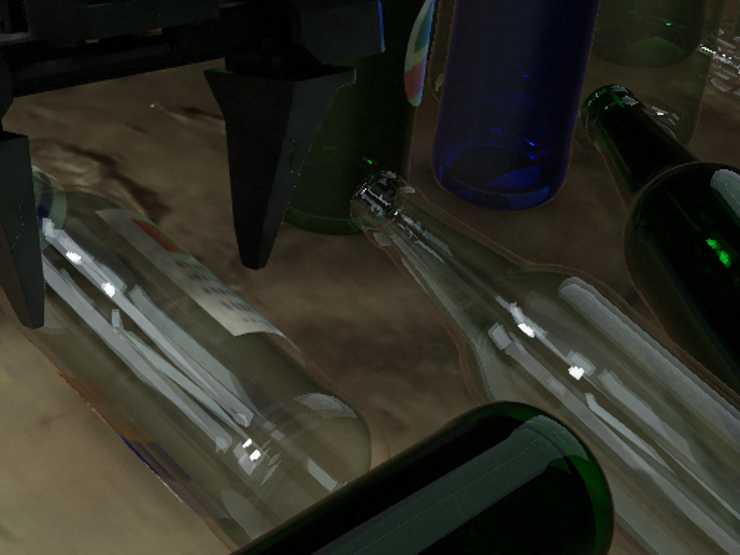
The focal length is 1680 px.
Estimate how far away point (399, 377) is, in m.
0.641
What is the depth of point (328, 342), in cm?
65.8
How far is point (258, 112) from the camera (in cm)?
59.2
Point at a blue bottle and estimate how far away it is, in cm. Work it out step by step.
Location: (500, 69)
Edges: (441, 88), (579, 110)
Span in the image = √((579 - 441)² + (110 - 88)²) = 140 px
Actual span ≈ 6.1 cm
Depth = focal length · actual span / span in the image = 1680 · 6.1 / 140 = 73.2 cm
